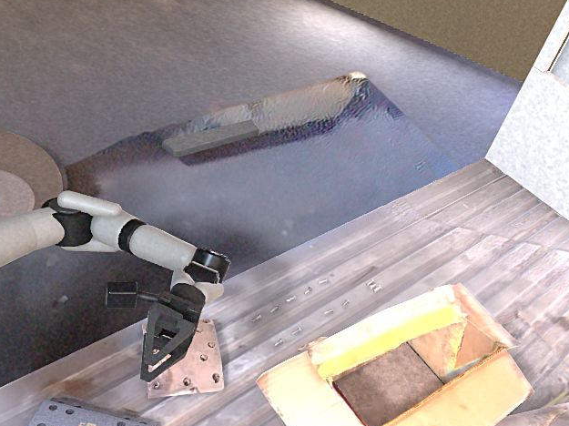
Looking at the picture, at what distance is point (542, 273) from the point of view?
173.5cm

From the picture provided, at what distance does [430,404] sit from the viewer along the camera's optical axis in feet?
3.404

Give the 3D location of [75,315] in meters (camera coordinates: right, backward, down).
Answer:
(-0.696, -2.075, 0.348)

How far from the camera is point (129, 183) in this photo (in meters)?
2.622

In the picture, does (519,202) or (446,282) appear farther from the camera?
(519,202)

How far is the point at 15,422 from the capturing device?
1.134m

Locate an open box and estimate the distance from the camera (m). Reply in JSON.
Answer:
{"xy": [319, 394], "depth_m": 1.013}

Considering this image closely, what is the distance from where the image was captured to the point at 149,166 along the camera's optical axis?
273.3cm

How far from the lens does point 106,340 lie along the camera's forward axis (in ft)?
4.227

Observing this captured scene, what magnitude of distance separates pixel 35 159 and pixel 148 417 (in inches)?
63.03

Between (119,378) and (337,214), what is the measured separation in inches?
64.92

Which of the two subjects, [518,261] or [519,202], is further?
[519,202]

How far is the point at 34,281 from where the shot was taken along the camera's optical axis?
2.150 m

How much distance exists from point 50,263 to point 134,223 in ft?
4.121

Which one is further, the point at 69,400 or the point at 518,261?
the point at 518,261

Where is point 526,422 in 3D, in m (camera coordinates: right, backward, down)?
(0.494, -1.143, 0.429)

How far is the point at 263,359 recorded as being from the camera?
132.3cm

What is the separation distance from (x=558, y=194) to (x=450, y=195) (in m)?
0.396
